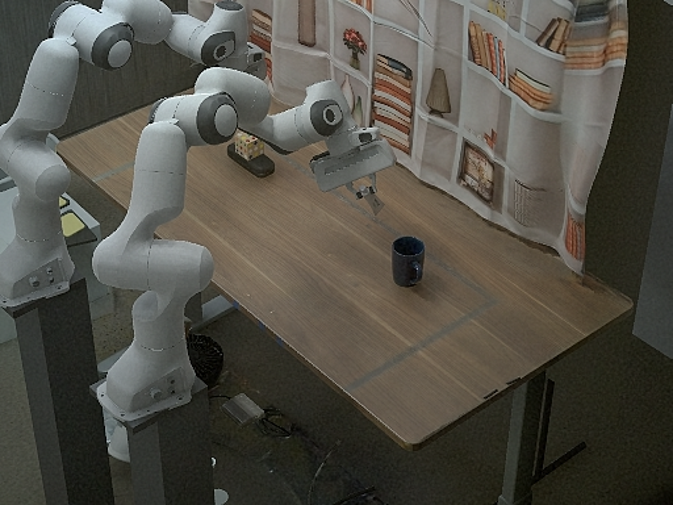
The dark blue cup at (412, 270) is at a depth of 3.5 metres.
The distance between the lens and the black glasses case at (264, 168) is 3.9 metres.
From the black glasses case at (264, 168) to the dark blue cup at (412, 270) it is 0.6 metres.
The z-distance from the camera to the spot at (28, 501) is 4.1 metres.
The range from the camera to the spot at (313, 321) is 3.5 metres.
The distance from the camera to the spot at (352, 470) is 4.3 metres.
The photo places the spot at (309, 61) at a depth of 4.1 metres.
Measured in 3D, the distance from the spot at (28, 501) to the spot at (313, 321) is 1.2 metres.
